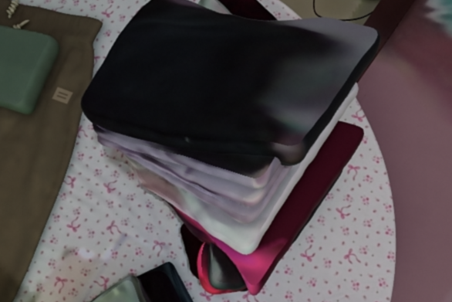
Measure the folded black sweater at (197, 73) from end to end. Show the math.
Actual size ≈ 35.3 cm
Edge pixels: (105, 59), (346, 97)
Apparent size = sqrt((346 - 105)^2 + (97 - 59)^2) = 244 px
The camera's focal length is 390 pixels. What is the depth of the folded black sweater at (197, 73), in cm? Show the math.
Distance from the camera = focal length * actual size / apparent size = 390 * 35.3 / 244 = 56.4 cm
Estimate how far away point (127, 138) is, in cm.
57.3
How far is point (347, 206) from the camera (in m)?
0.74
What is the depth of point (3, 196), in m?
0.78
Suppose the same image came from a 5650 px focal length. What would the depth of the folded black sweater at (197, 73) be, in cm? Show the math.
Distance from the camera = focal length * actual size / apparent size = 5650 * 35.3 / 244 = 817.4 cm
